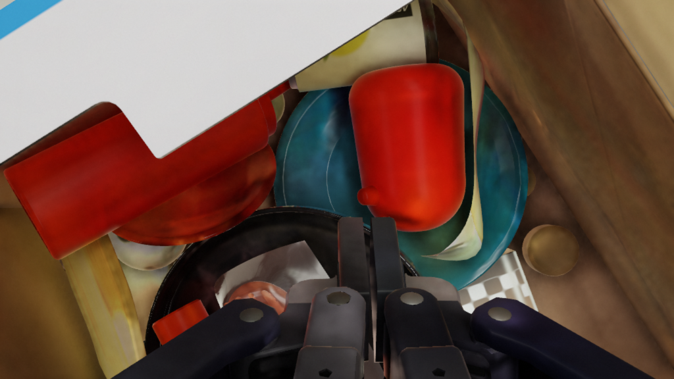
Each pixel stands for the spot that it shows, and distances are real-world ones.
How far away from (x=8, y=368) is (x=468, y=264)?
0.167 metres

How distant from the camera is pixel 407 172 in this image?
271mm

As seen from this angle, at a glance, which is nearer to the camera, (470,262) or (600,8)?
(600,8)

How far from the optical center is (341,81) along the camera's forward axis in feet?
0.952

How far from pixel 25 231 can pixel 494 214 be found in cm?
19.2

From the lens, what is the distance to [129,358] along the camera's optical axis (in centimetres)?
28.4

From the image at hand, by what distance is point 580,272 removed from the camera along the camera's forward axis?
1.050 ft

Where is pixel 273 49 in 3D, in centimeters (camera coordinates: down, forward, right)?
(-3.1, 17.2, -1.4)

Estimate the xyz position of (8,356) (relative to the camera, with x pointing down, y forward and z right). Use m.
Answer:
(0.056, 0.261, -0.110)

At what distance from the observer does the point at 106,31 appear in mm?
175

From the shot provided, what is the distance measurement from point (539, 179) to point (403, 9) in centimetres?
9.4

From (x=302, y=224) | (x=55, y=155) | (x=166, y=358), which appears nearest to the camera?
(x=166, y=358)

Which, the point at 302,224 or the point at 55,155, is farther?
the point at 302,224

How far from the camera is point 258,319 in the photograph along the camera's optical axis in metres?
0.162

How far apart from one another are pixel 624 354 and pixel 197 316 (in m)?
0.173

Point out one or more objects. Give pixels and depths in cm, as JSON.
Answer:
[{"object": "brown short cylinder", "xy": [561, 251], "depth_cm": 30.1}, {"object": "pale yellow curved sheet", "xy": [472, 243], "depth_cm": 28.6}]

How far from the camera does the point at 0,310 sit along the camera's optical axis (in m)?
0.273

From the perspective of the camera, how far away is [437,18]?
0.327m
